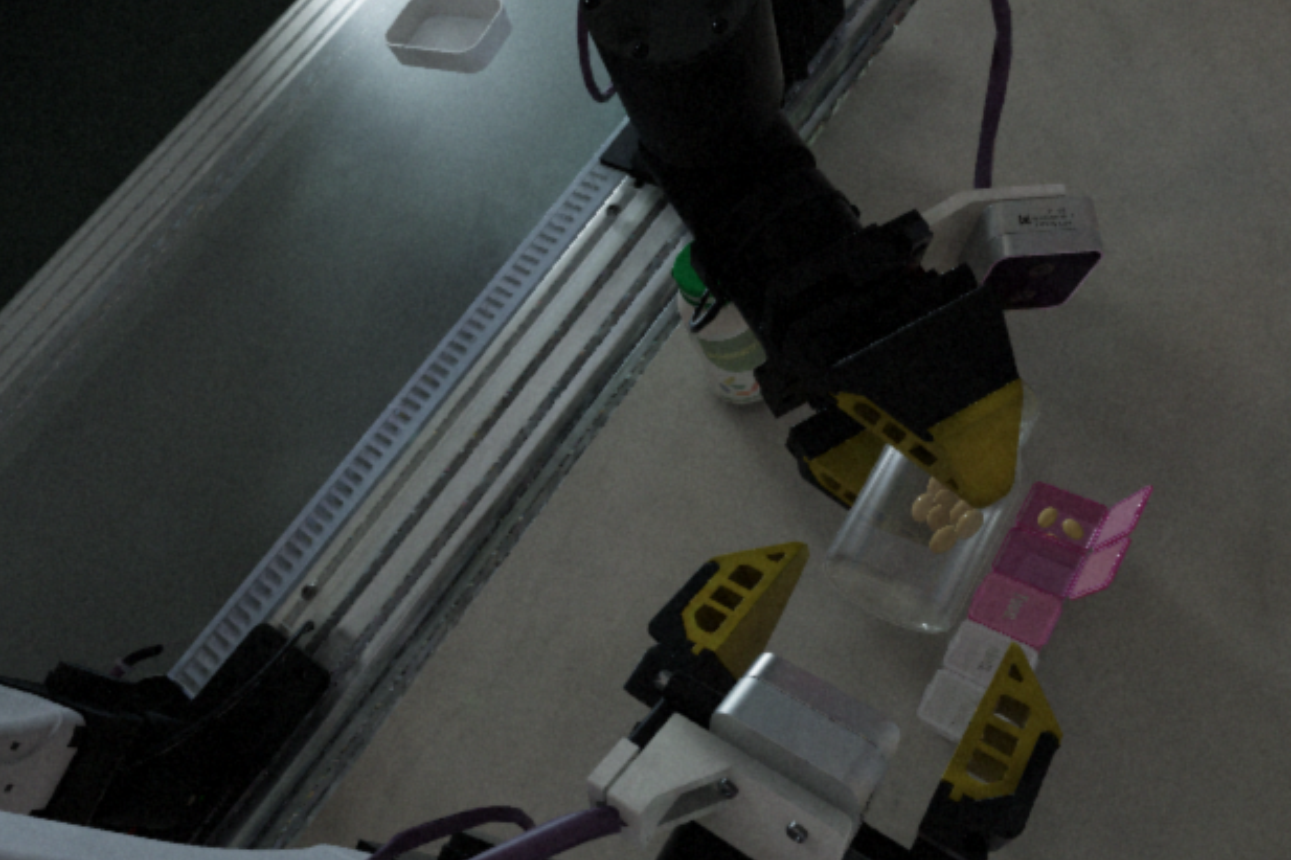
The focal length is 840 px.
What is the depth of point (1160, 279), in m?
0.496
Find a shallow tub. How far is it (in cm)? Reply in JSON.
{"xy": [459, 44], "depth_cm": 76.4}
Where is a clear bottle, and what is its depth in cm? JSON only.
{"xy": [927, 547], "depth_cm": 28.0}
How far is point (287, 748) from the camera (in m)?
0.529
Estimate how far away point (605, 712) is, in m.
0.482
